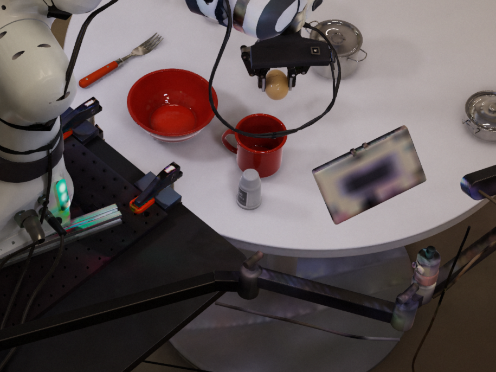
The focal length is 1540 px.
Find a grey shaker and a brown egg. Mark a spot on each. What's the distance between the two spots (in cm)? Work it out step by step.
Grey shaker: at (253, 197), depth ≈ 265.7 cm
Brown egg: at (273, 90), depth ≈ 276.0 cm
Difference in the image plane ≈ 18.8 cm
Depth difference = 276.0 - 265.7 = 10.3 cm
Total distance = sqrt(difference in the image plane^2 + depth difference^2) = sqrt(18.8^2 + 10.3^2) = 21.4 cm
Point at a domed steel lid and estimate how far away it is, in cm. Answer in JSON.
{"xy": [495, 108], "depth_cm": 279.0}
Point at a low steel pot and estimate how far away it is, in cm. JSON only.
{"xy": [481, 133], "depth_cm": 278.8}
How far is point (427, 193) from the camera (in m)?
2.718
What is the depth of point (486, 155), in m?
2.783
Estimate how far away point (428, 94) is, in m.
2.879
